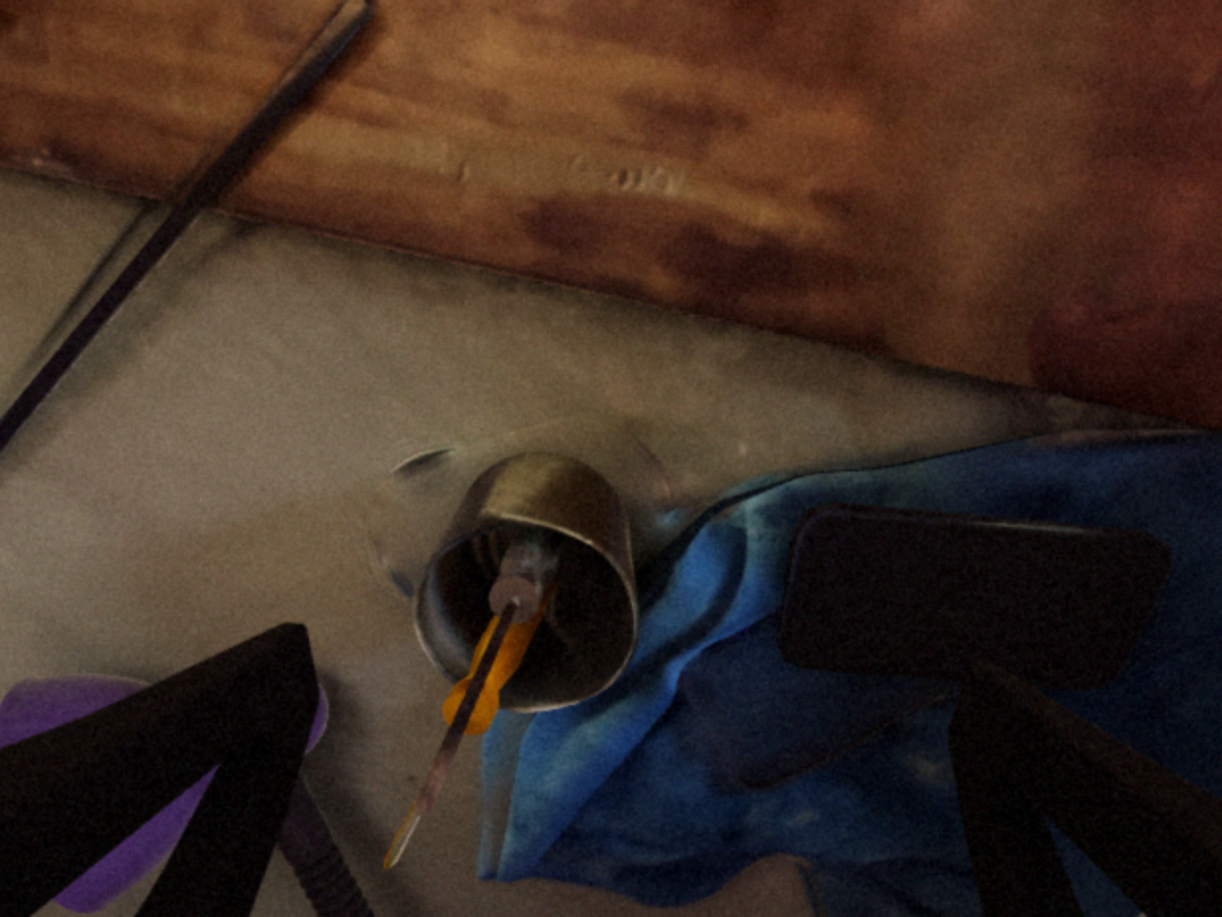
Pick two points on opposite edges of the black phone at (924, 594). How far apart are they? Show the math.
Physical size ≈ 15.8 cm
Opposite edges: (784, 582), (1150, 615)
Size in the image = √((1150 − 784)² + (615 − 582)²) = 367 px
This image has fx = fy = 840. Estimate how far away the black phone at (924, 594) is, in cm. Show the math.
Distance from the camera = focal length × physical size ÷ size in the image = 840 × 15.8 ÷ 367 = 36.2 cm
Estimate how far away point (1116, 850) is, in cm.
7.8
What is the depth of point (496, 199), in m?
0.321
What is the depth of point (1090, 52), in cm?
29.9
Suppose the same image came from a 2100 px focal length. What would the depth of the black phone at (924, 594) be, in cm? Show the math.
Distance from the camera = focal length × physical size ÷ size in the image = 2100 × 15.8 ÷ 367 = 90.4 cm
